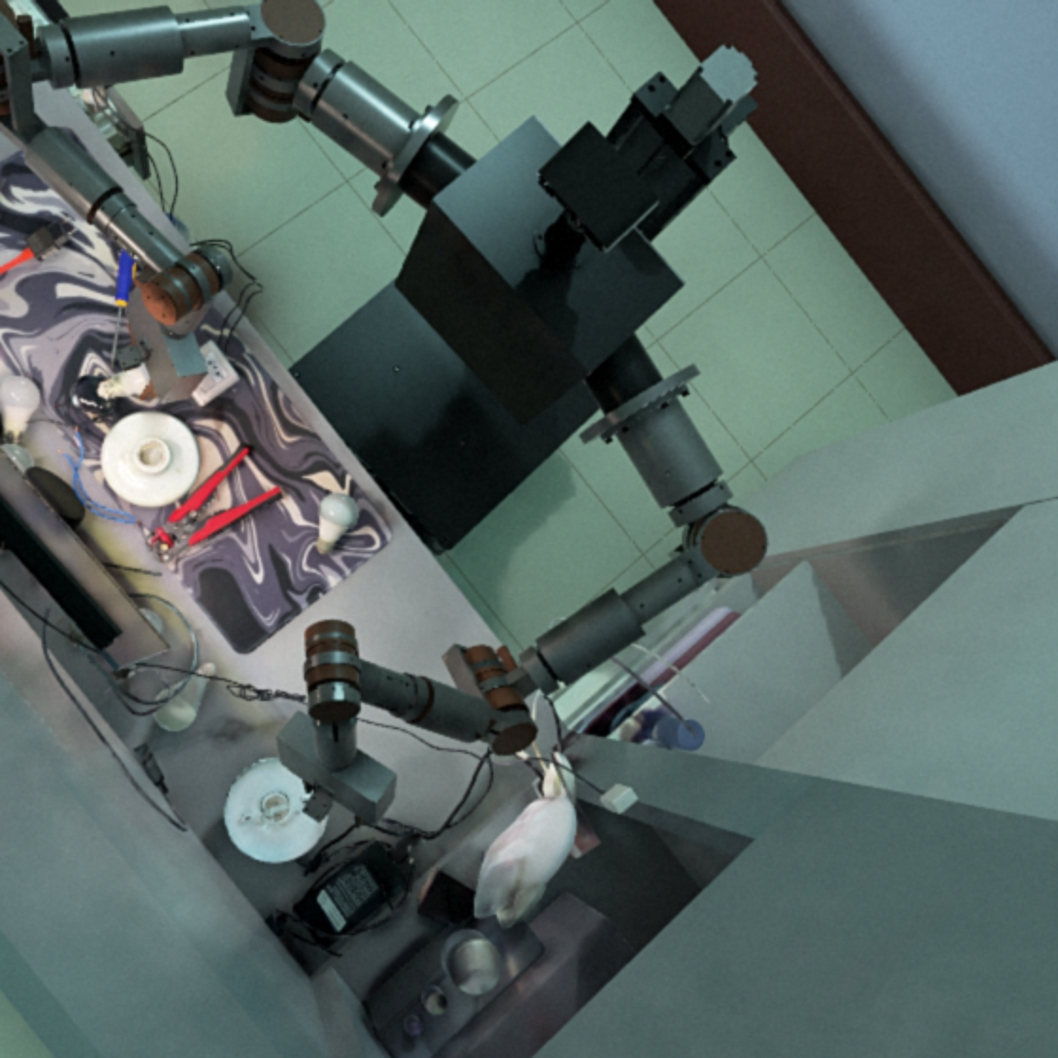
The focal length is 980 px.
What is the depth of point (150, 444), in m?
1.407
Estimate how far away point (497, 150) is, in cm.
121.1
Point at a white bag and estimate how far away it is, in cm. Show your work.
Position in the image: (548, 822)
Endpoints: (487, 916), (563, 797)
Apparent span = sqrt((563 - 487)^2 + (916 - 797)^2) = 141 px
Physical span: about 18.4 cm
Distance = focal length * physical span / apparent span = 980 * 18.4 / 141 = 127.9 cm
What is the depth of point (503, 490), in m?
1.938
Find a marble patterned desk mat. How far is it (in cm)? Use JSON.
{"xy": [278, 545], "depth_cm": 146.9}
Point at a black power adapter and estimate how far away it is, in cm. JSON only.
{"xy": [335, 915], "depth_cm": 138.3}
